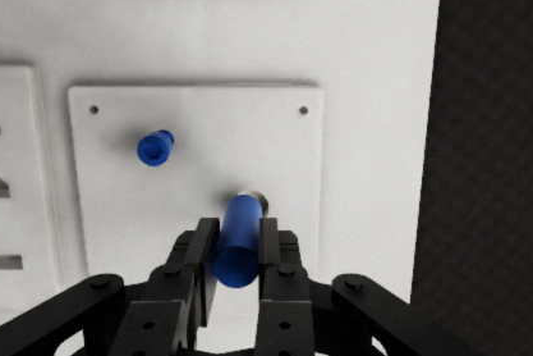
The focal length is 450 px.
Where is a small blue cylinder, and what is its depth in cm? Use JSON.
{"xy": [150, 154], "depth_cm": 18.3}
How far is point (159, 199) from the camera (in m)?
0.204
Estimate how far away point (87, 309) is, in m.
0.110
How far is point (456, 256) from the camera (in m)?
0.227
